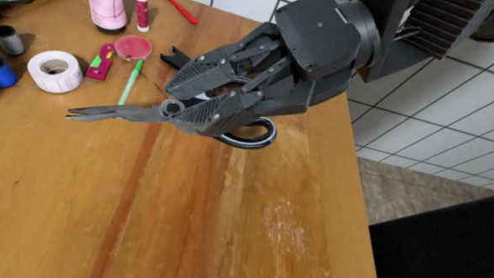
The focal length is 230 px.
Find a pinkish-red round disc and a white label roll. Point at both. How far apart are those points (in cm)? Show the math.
Pinkish-red round disc: pixel (130, 43), depth: about 36.1 cm
White label roll: pixel (42, 59), depth: about 28.9 cm
Gap in the image plane: about 9.6 cm
Depth gap = 36.1 - 28.9 = 7.2 cm
Total distance = sqrt(gap in the image plane^2 + depth gap^2) = sqrt(9.6^2 + 7.2^2) = 12.0 cm
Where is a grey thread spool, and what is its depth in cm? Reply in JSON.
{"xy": [13, 46], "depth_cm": 29.6}
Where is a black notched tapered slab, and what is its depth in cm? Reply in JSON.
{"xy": [175, 63], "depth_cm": 36.1}
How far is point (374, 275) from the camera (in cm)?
27.5
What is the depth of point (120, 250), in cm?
22.4
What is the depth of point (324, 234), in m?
0.286
